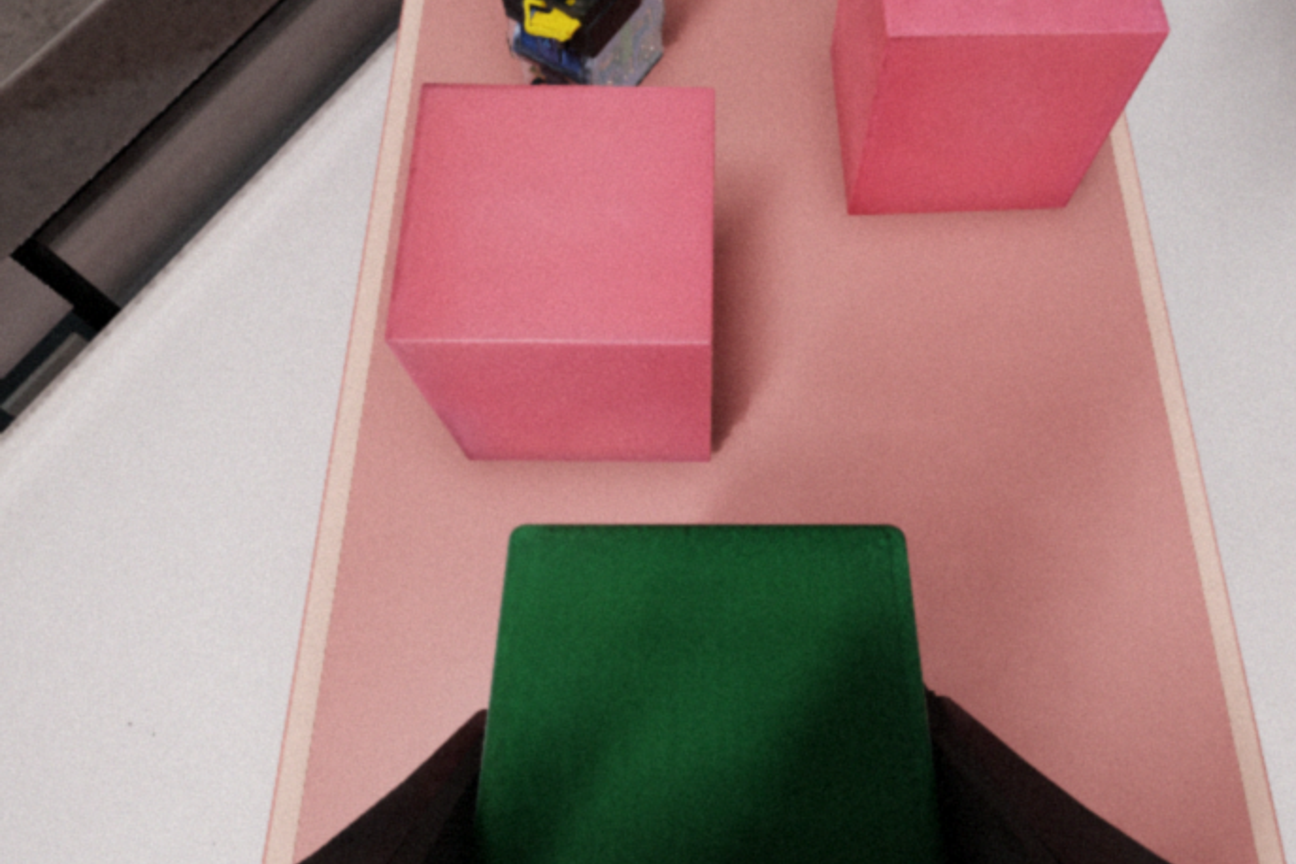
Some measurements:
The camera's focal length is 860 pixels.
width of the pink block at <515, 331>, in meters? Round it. My estimate is 0.06m.
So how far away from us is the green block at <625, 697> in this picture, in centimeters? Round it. The green block at <625, 697> sits about 9cm away.
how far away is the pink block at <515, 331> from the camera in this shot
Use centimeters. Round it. Roughly 15cm from the viewpoint.
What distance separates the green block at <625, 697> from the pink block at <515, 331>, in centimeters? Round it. I'd say 8cm.
